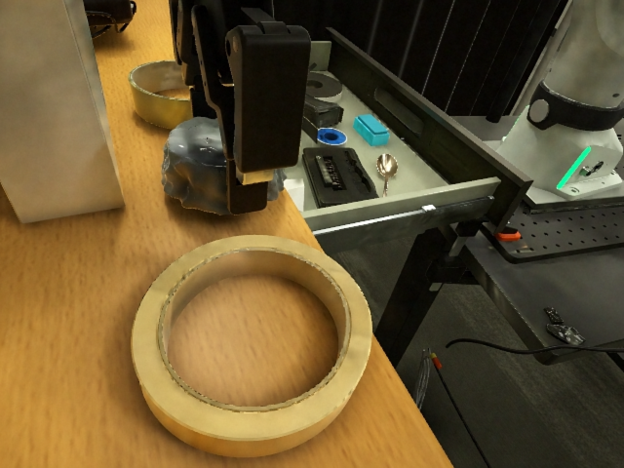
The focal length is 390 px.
From the viewpoint of this photo, the small shiny packet near x=564, y=334 is 47.7cm away.
The z-distance from the camera to the cyan block near x=369, y=131 is 63.9cm.
For point x=38, y=120 versus the masking tape roll near x=305, y=411, closer to the camera is the masking tape roll near x=305, y=411.
Between point x=590, y=456 and the small shiny packet near x=564, y=334, the distance is 98.2cm.
Seen from the camera, point x=387, y=114 lies at a depth of 72.2cm.
Point x=590, y=456 is at a depth of 113.6cm.
In the real scene, the masking tape roll near x=305, y=411 and the cyan block near x=369, y=131 are separated by 55.8cm, point to point.
